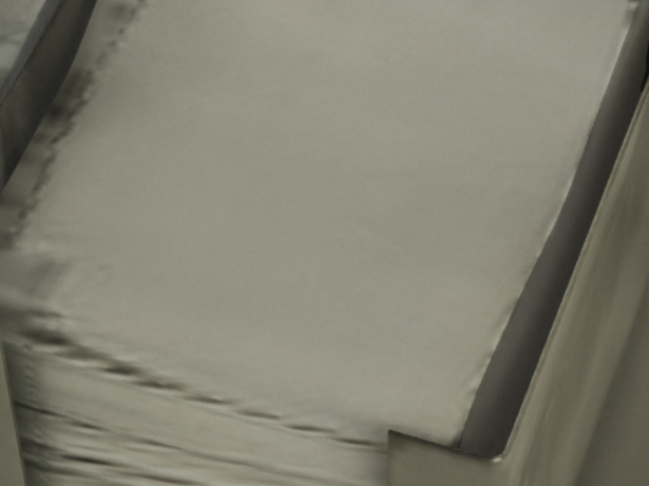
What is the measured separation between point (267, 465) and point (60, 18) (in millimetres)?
122

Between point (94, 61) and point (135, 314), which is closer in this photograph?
point (135, 314)

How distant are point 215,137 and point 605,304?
0.102 m

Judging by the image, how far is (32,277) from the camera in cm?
56.5

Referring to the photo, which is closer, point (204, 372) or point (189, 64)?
point (204, 372)

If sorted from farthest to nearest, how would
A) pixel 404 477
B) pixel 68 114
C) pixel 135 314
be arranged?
pixel 68 114, pixel 135 314, pixel 404 477

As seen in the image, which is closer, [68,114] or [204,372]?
[204,372]

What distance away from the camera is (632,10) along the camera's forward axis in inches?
23.21

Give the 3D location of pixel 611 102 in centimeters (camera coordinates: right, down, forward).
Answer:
(6.8, -3.3, 59.4)

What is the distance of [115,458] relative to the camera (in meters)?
0.571

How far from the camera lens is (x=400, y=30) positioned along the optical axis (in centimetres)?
59.7

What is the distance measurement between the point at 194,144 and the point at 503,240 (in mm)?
78

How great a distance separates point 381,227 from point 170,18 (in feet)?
0.257

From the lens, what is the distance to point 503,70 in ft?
1.938

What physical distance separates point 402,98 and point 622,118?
60 mm

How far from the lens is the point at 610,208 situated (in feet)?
1.850

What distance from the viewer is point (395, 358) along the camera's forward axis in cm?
55.0

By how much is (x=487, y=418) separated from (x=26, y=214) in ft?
0.381

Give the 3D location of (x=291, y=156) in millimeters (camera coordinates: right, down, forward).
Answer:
(-8, -20, 586)

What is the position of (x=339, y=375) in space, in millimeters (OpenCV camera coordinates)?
(3, 29, 547)

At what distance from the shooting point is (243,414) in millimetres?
543

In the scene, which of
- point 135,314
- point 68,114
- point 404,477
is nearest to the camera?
point 404,477

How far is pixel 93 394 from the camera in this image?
0.556 metres
